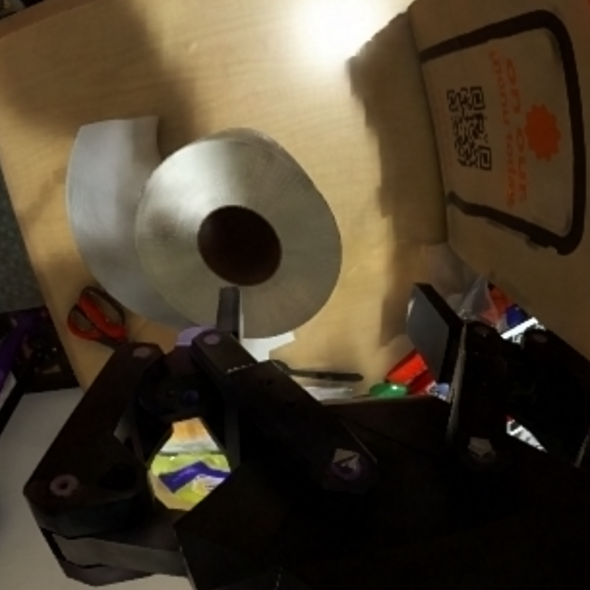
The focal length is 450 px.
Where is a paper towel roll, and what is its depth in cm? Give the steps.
Pixel: (287, 279)
Edges: (67, 210), (342, 245)
Size in pixels = √((342 − 67)² + (245 − 210)²) = 277 px
True size ≈ 15.3 cm
Depth = focal length × true size / size in pixels = 450 × 15.3 / 277 = 24.9 cm
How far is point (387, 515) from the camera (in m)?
0.066
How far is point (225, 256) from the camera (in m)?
0.271
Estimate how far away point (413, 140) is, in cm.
46.3
